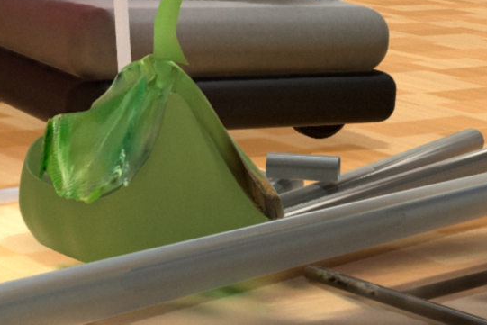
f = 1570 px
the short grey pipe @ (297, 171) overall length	0.08 meters
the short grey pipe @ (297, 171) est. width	0.03 meters
